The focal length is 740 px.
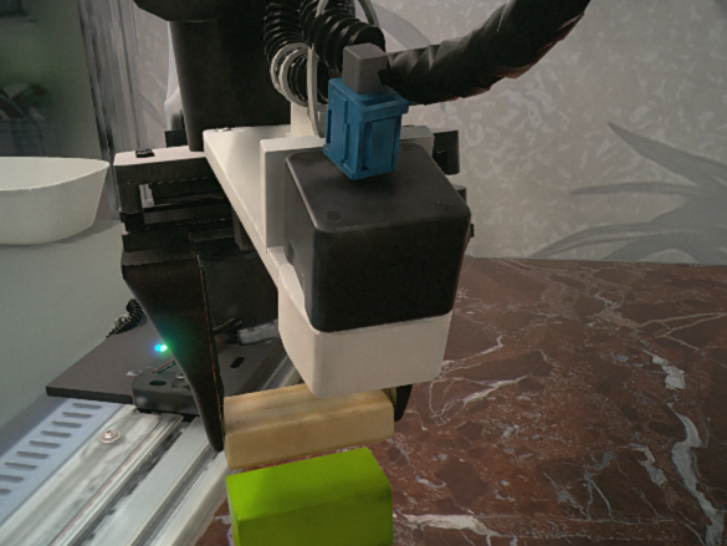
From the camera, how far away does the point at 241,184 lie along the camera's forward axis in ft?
0.604

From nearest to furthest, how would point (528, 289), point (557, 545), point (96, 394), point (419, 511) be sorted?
point (557, 545) → point (419, 511) → point (96, 394) → point (528, 289)

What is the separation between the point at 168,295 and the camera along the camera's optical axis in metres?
0.209

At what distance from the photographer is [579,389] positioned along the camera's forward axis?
1.519 ft

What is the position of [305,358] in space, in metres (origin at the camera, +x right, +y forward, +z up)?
(-0.012, 0.156, -0.018)

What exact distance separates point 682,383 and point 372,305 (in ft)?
1.253

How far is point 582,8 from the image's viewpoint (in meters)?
0.107

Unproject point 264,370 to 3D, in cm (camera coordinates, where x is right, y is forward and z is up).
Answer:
(-6.4, 46.8, -6.2)

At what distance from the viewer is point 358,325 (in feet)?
0.483

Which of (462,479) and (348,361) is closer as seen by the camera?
(348,361)

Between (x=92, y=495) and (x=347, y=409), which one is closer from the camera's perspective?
(x=347, y=409)

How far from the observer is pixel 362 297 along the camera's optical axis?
143 millimetres

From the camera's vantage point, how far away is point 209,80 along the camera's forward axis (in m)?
0.212

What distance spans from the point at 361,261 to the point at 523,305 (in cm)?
47.4

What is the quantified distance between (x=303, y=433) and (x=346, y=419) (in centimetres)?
1.5

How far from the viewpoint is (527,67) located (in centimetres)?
12.2
